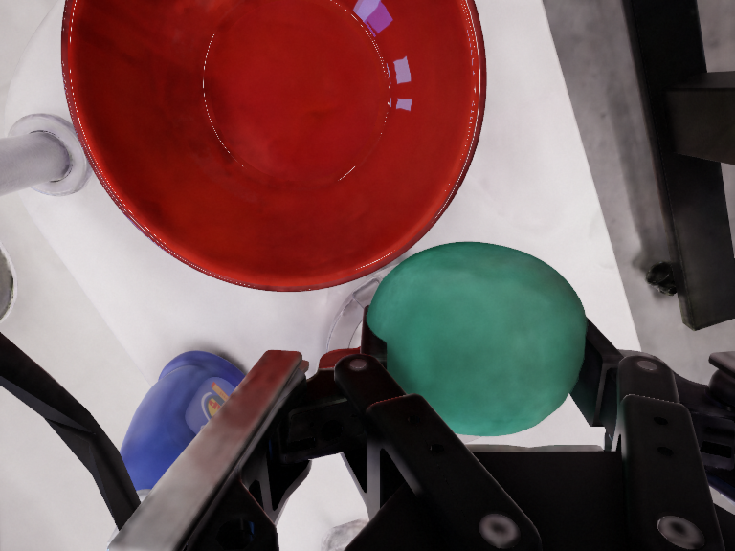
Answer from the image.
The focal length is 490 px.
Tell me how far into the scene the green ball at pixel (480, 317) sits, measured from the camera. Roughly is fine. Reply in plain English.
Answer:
13cm.
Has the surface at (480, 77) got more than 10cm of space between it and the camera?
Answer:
Yes.
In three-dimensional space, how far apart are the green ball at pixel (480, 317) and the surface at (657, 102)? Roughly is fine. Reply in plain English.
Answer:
60cm
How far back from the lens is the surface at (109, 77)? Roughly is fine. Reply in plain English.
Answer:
Roughly 20cm.
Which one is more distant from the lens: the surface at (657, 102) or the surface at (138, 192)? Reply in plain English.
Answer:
The surface at (657, 102), it's more distant.
